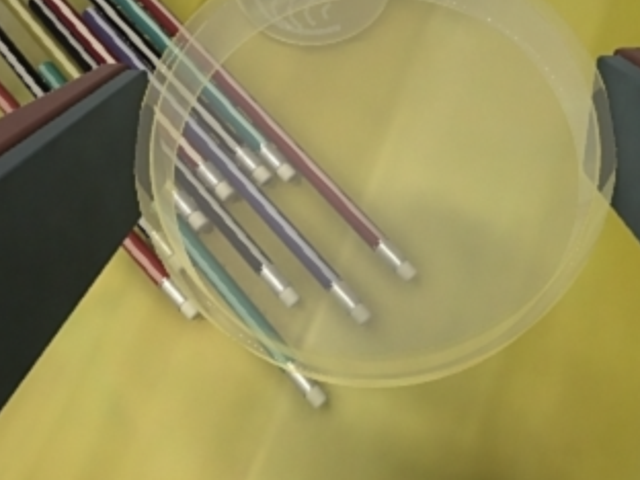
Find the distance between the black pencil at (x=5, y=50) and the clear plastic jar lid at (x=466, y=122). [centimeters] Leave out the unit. 24.6
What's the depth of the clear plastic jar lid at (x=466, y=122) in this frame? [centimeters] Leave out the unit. 8.8
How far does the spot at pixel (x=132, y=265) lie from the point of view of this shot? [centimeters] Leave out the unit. 24.3
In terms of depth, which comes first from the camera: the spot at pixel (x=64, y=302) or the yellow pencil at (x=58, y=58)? spot at pixel (x=64, y=302)
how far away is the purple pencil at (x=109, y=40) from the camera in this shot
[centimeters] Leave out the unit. 26.6
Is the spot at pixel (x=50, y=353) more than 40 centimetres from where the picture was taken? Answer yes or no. no
